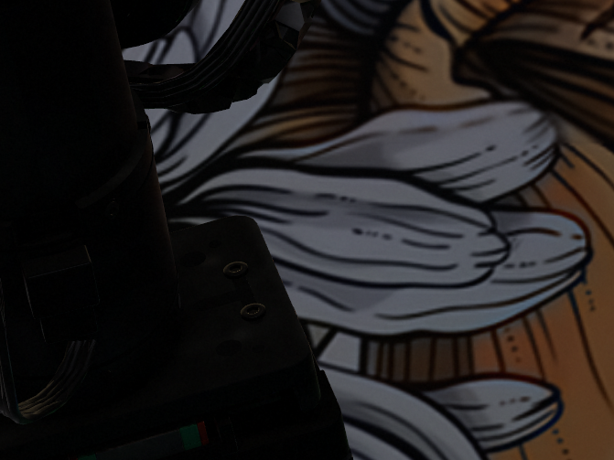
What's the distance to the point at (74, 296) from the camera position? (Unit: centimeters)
99.9 cm.

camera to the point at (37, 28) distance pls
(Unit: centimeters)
97.5 cm.

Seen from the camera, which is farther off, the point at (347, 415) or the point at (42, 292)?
The point at (347, 415).

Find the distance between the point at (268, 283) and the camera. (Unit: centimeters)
105.4 cm.

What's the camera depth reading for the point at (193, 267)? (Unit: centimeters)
106.4 cm.

